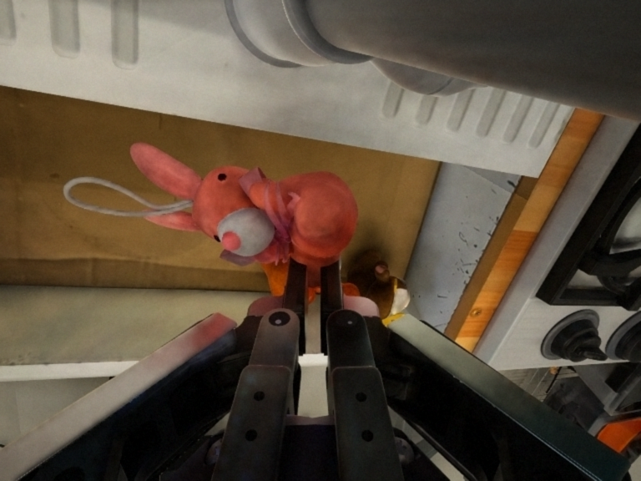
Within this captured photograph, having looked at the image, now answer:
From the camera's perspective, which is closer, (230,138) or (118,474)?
(118,474)

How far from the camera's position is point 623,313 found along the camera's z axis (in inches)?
11.58

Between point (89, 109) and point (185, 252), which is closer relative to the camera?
point (89, 109)

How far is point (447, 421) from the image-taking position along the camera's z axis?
10.6 centimetres

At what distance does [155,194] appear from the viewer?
0.261 metres

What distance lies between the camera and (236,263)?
15.6cm

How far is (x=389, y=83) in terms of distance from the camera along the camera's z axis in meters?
0.167

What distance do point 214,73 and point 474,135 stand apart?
13.1 cm

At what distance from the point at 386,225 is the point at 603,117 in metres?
0.156

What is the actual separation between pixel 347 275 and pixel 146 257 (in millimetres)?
154

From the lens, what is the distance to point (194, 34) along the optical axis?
0.138 meters

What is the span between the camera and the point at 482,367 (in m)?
0.095

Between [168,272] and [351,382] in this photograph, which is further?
[168,272]

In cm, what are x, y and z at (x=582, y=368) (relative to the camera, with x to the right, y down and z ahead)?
(81.1, 39.7, 115.6)

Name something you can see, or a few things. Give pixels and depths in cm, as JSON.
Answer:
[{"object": "pink plush bunny toy", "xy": [224, 202], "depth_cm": 11.8}]

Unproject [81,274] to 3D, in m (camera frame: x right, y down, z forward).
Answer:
(-0.168, 0.024, 0.262)

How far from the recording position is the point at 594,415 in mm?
1129

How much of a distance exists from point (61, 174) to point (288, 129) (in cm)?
17.2
